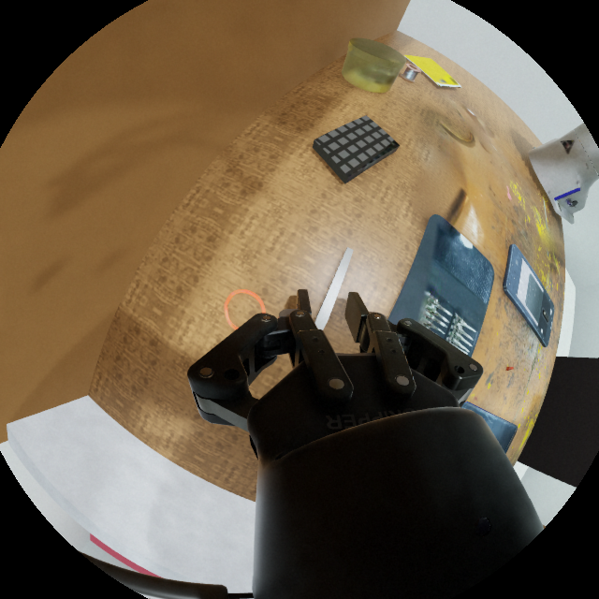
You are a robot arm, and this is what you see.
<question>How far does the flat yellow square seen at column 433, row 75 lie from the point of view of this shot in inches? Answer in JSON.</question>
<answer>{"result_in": 9.5}</answer>
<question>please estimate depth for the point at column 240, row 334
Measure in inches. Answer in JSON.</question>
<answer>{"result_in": 4.1}</answer>
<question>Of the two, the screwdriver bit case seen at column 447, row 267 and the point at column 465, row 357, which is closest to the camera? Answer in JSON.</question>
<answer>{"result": "point at column 465, row 357"}</answer>
